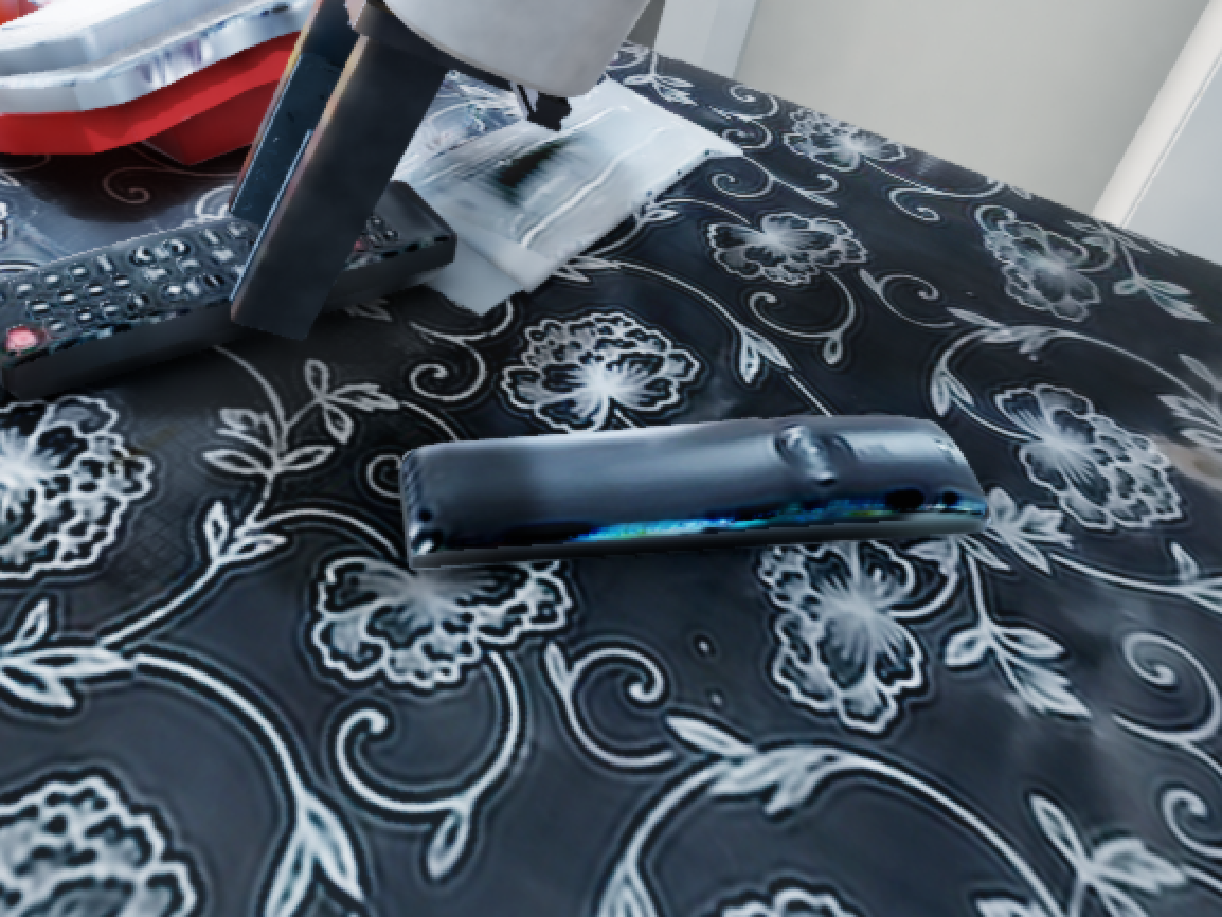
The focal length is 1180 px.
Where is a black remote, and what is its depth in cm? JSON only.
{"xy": [90, 314], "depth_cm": 35.0}
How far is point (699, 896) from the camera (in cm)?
26.0
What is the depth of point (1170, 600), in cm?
35.0
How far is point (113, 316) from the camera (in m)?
0.350
